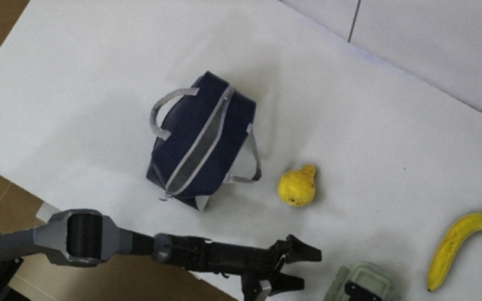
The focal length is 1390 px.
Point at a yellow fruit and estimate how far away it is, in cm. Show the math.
Position in the image: (297, 186)
Endpoints: (278, 185), (314, 185)
Size in pixels = 314 − 278 = 36 px
Physical size ≈ 7.2 cm
Distance = focal length × physical size ÷ size in pixels = 1390 × 7.2 ÷ 36 = 278.0 cm
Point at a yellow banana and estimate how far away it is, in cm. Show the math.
Position in the image: (453, 236)
Endpoints: (427, 280), (477, 213)
Size in pixels = √((477 − 427)² + (280 − 213)²) = 84 px
Physical size ≈ 16.7 cm
Distance = focal length × physical size ÷ size in pixels = 1390 × 16.7 ÷ 84 = 276.3 cm
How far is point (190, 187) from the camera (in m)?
2.620
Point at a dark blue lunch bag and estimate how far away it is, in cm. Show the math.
Position in the image: (213, 146)
Endpoints: (174, 90), (224, 183)
Size in pixels = √((224 − 174)² + (183 − 90)²) = 106 px
Physical size ≈ 21.0 cm
Distance = focal length × physical size ÷ size in pixels = 1390 × 21.0 ÷ 106 = 275.4 cm
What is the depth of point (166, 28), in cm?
286.3
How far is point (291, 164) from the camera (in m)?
2.805
